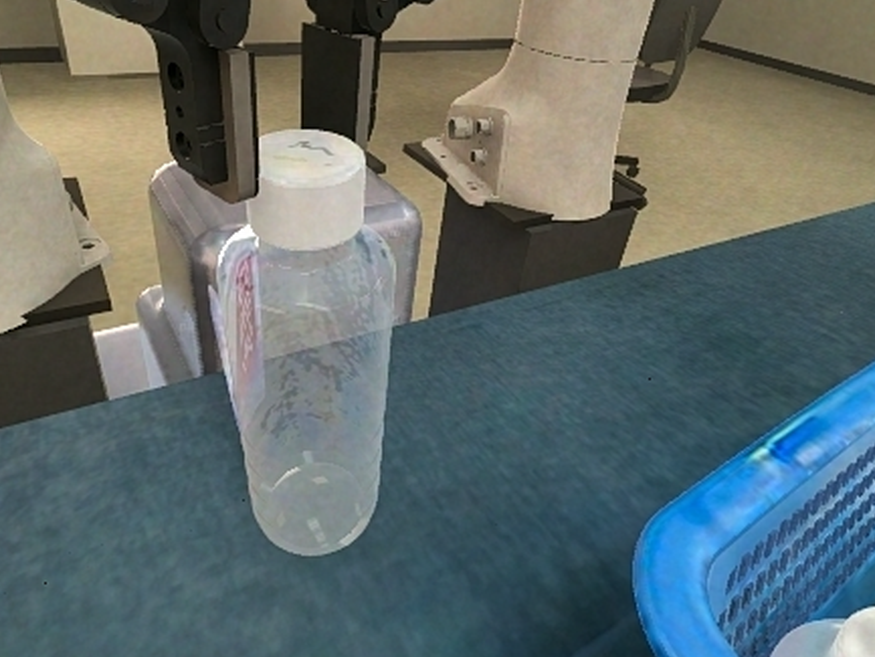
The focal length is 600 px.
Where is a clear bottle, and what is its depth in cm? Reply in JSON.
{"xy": [318, 366], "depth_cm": 17.4}
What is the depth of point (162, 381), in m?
0.567
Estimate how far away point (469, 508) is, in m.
0.285
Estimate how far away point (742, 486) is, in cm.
17.7
